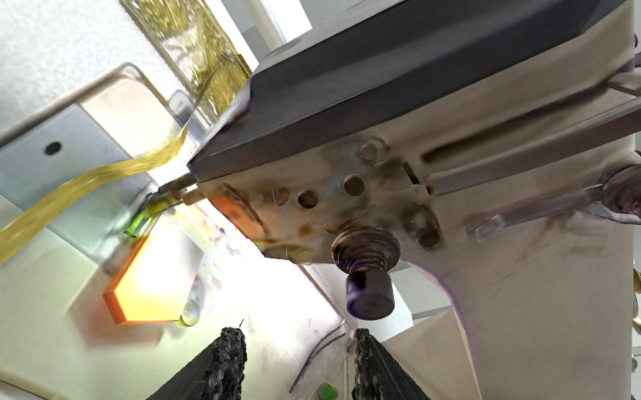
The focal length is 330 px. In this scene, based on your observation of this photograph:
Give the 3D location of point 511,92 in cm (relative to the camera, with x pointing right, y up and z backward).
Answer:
(5.6, 3.2, -9.7)

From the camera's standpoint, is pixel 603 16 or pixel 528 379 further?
pixel 528 379

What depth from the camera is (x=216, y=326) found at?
0.206 meters

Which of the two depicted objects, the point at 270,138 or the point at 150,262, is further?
the point at 150,262

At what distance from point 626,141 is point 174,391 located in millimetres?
146

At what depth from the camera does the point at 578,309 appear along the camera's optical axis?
0.476ft

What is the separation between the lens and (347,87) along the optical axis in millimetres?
106

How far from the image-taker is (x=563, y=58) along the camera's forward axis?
92mm

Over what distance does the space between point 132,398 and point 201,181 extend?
101 mm

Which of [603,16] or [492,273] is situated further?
[492,273]

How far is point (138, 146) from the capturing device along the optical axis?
0.200 meters

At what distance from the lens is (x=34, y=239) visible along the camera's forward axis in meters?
0.134

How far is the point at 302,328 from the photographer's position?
0.983 feet

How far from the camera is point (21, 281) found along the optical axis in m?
0.125

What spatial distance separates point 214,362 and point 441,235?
0.091 metres

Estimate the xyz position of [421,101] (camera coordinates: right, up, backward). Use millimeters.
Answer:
(31, 30, -101)

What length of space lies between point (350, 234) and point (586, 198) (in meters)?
0.080
